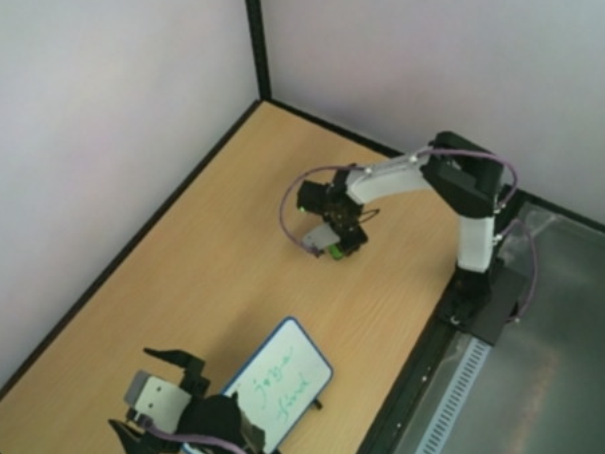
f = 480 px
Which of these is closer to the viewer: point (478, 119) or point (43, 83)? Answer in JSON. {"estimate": "point (43, 83)"}
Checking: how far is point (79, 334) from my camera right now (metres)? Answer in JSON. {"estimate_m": 1.098}
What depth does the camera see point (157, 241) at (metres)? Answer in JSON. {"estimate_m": 1.211}
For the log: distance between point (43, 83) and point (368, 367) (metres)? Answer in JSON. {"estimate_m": 0.850}
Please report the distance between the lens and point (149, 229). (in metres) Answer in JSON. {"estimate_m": 1.256}
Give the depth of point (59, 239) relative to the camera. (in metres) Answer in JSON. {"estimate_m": 1.004}
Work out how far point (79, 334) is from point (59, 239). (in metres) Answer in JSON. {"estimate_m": 0.248}
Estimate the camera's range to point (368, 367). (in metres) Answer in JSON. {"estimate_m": 1.042}
